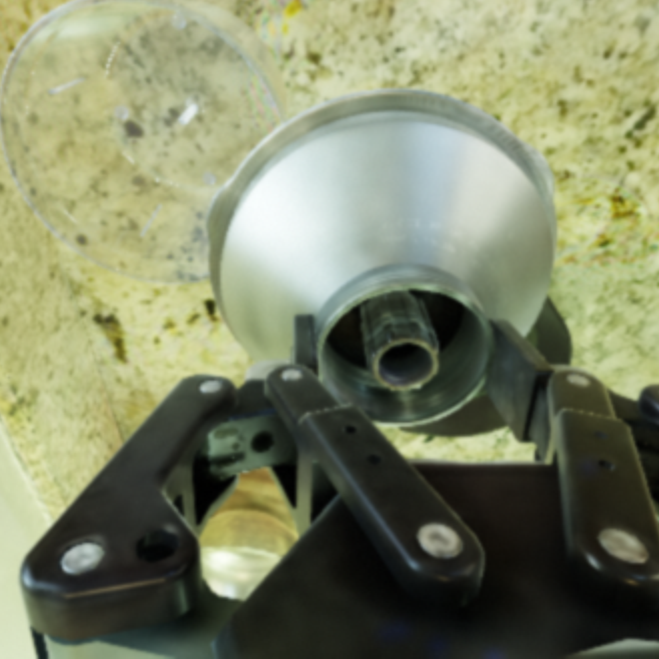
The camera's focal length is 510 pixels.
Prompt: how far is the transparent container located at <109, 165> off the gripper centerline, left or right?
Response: 152 mm to the left

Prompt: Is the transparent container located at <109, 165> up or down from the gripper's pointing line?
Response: up

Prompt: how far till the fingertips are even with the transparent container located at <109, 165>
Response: approx. 174 mm

